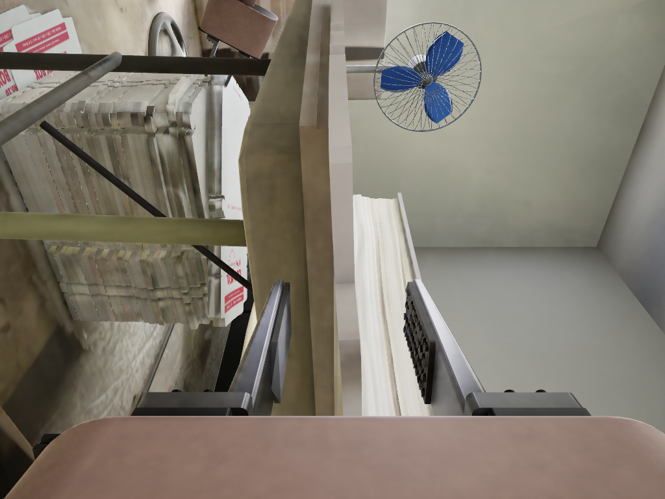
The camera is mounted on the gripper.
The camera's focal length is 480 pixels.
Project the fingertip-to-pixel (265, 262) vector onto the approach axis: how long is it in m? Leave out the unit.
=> 0.116
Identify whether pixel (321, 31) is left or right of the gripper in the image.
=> left
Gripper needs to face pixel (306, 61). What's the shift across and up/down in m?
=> left by 0.021, up by 0.101
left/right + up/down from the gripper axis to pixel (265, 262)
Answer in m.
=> left by 0.052, down by 0.024
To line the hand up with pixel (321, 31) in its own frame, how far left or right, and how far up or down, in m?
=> left by 0.013, up by 0.120
